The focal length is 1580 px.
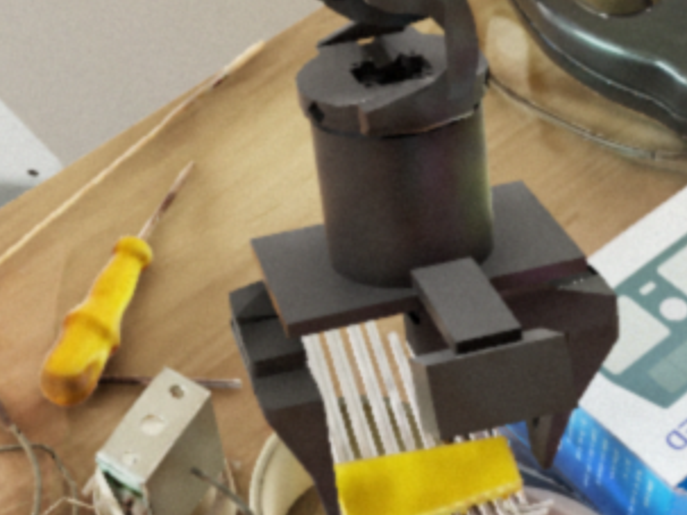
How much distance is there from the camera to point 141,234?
0.735m

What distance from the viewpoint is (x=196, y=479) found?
0.600 metres

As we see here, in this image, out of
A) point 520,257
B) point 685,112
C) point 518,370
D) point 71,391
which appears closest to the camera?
point 518,370

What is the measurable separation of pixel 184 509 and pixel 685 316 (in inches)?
8.30

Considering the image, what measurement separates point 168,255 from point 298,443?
231 millimetres

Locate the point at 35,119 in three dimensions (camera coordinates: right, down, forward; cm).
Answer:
(-36.3, -16.3, 186.0)

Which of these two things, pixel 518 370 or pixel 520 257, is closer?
pixel 518 370

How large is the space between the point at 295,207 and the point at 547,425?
0.736ft

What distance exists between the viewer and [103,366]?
0.688 m

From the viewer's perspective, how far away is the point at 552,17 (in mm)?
743

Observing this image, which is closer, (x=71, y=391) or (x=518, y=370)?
(x=518, y=370)

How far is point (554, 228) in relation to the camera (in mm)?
541

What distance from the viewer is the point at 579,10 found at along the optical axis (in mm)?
736

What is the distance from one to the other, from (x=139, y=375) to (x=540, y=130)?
234 mm

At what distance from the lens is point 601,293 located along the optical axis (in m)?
0.532

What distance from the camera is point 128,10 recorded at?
6.468 feet

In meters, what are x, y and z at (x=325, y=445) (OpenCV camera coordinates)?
(-0.006, 0.064, 0.535)
